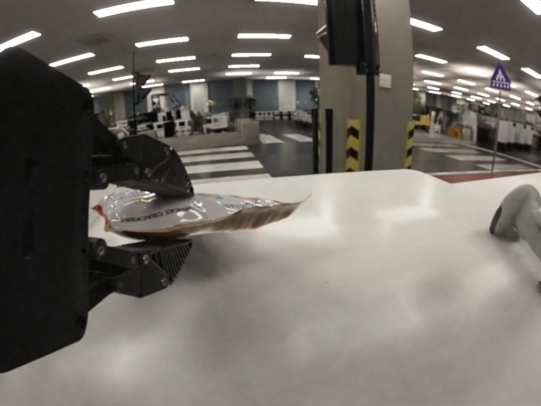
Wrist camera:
Of the snack bag at (135, 214) and the surface at (351, 261), which has the smaller depth? Use a full sentence.

In this photo, of the snack bag at (135, 214) and the surface at (351, 261), the one closer to the camera is the snack bag at (135, 214).

How far away from the viewer does the surface at (457, 230) sit? No need to be exact. Use a full sentence.

The image puts the surface at (457, 230) at a depth of 33 centimetres.

What's the camera's distance to the surface at (168, 188)? No need to be exact. Use a full sentence.

Relative to the camera, the surface at (168, 188) sits at a depth of 16 centimetres.

what is distance between the snack bag at (135, 214) and the surface at (460, 365)
No need to be exact. Use a full sentence.

In the real scene, the snack bag at (135, 214) and the surface at (460, 365) are separated by 24 centimetres, point to point.

Tell me the distance between the camera and the surface at (460, 365). No need to be exact. Use a full sentence.

The distance from the camera to the surface at (460, 365) is 14 centimetres.

Tell me how far into the scene the surface at (391, 195) sits, measured from the camera. No need to be exact. Use a full sentence.

The surface at (391, 195) is at a depth of 48 centimetres.

Kindly provide the distance between the surface at (457, 230) and the surface at (231, 375). No need to be exact. Use a full sentence.

A string stretched from the surface at (457, 230) to the surface at (231, 375) would measure 35 centimetres.

Find which of the surface at (328, 265) and the surface at (231, 375) lies farther from the camera. Use a full sentence.

Comparing the surface at (328, 265) with the surface at (231, 375), the object at greater depth is the surface at (328, 265).

